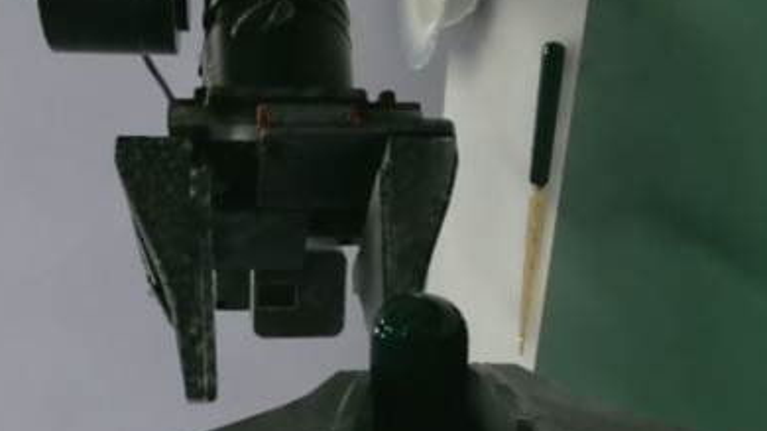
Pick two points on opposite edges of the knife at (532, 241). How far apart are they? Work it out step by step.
Actual size: about 19.8 cm
Endpoints: (520, 355), (555, 41)
Apparent size = sqrt((555 - 520)^2 + (355 - 41)^2) = 316 px
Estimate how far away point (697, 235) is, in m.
0.341
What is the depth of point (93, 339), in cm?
88.0
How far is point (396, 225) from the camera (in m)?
0.252
